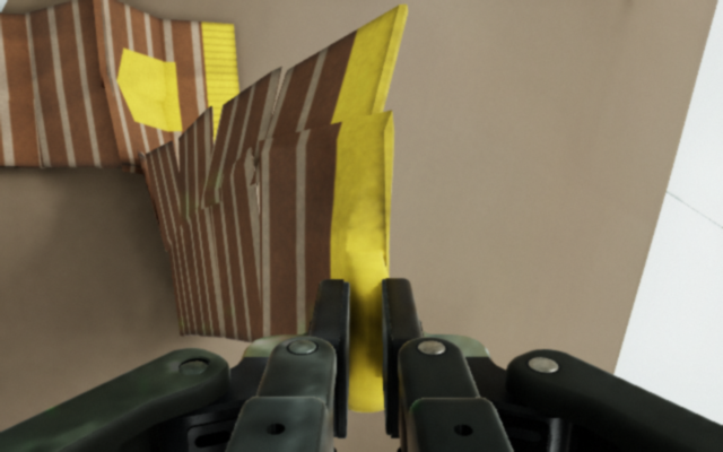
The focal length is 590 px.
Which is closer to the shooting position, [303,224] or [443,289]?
[303,224]

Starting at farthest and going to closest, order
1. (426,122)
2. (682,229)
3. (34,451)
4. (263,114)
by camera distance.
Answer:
(682,229) > (426,122) > (263,114) > (34,451)

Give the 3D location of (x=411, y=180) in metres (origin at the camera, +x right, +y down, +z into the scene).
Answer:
(0.059, -0.053, 0.687)

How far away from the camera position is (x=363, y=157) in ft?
0.572

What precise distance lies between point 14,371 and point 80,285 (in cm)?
8.9

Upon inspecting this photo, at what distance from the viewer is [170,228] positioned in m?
0.438

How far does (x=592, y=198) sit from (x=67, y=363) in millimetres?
668

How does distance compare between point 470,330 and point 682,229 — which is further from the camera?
point 682,229

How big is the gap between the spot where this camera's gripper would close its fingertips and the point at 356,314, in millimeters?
9

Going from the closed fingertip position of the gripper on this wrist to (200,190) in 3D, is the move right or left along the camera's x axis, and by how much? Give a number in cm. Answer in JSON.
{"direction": "left", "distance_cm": 9.4}

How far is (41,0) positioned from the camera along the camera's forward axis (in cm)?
52.5

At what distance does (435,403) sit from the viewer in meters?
0.081

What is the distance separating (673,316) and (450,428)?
0.934 m

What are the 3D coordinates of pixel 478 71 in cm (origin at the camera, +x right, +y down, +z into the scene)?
(14.5, -19.2, 73.2)

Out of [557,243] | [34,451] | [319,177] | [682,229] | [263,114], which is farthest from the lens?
[682,229]

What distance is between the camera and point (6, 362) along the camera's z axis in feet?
1.667

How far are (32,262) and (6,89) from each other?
15.0 centimetres

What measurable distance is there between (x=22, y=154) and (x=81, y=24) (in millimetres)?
123

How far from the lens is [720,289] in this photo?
93.1cm

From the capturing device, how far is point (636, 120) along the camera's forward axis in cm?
85.3

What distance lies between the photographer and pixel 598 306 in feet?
2.667

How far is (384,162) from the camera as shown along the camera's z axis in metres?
0.168

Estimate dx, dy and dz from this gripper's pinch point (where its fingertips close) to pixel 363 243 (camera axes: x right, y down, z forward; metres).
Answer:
(-0.001, -0.018, 0.009)

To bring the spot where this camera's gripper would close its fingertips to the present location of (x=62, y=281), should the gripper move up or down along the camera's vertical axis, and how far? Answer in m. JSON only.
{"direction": "down", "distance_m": 0.027}

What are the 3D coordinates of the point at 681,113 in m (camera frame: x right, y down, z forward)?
(0.487, -0.171, 0.896)

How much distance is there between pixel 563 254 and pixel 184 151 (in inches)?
22.27

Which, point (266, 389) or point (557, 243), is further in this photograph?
point (557, 243)
